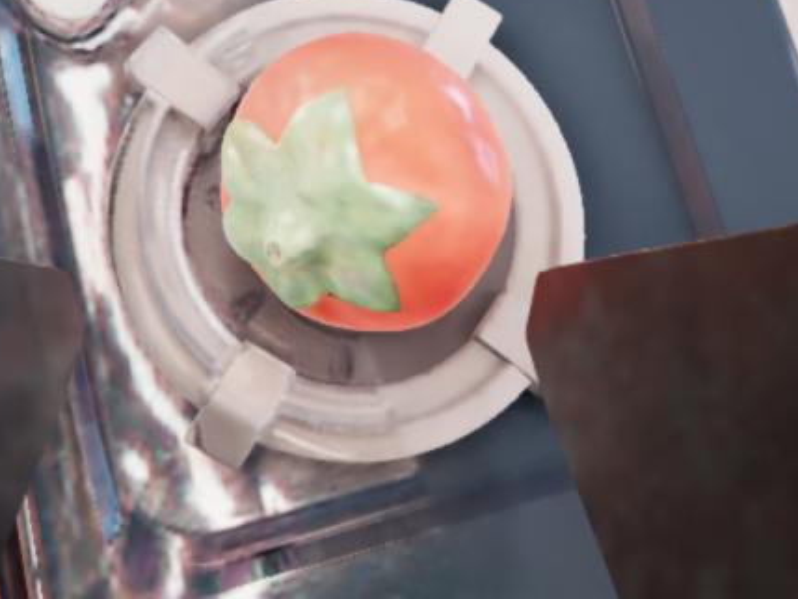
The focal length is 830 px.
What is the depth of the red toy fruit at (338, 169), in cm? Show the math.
Physical size ≈ 3.7 cm
Opposite edges: (236, 115), (494, 251)
Apparent size = √((494 - 236)² + (251 - 115)²) = 292 px
Distance from the camera = focal length · physical size / apparent size = 830 · 3.7 / 292 = 10.5 cm
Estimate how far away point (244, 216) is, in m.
0.109
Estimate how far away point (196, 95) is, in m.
0.136
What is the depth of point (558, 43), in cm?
15.6
